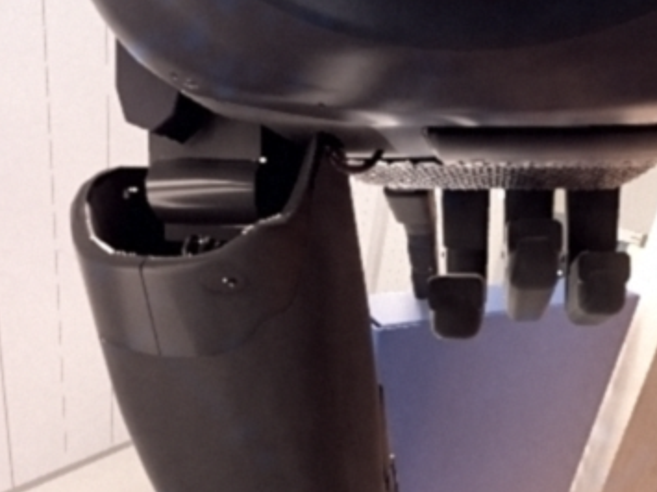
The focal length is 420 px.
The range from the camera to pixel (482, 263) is 13 cm.
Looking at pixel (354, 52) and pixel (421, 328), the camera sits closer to pixel (354, 52).
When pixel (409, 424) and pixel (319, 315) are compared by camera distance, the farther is pixel (409, 424).
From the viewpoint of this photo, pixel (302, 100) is 5 cm away.
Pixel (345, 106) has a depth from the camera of 4 cm.
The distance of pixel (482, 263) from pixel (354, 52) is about 11 cm.
